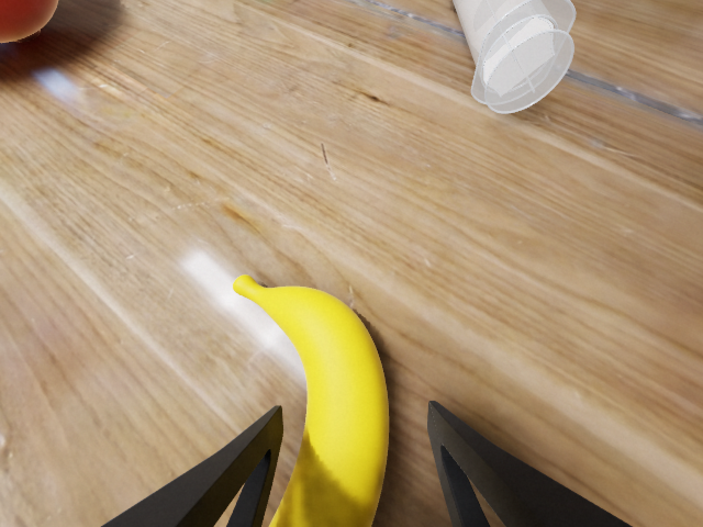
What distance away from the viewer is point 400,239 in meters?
0.16

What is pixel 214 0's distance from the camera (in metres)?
0.26

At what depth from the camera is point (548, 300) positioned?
0.464 feet

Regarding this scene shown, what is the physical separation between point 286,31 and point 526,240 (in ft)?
0.98

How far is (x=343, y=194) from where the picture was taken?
0.555 feet

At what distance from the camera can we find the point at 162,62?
224mm

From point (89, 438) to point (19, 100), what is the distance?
296 mm

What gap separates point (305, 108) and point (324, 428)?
0.23m

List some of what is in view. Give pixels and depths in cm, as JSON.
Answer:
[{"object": "yellow banana", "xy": [357, 466], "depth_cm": 8.4}]

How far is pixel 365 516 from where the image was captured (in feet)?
0.27

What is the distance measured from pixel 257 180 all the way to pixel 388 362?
6.06 inches

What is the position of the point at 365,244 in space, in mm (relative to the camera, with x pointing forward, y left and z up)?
(155, -9, 13)

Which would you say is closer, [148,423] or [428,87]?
[148,423]

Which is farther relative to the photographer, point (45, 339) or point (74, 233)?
point (74, 233)

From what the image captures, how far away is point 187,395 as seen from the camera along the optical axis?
0.412 ft

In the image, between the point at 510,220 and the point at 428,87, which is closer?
the point at 510,220

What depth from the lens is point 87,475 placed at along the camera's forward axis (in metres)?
0.11

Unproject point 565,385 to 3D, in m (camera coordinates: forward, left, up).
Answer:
(0.125, -0.114, -0.065)
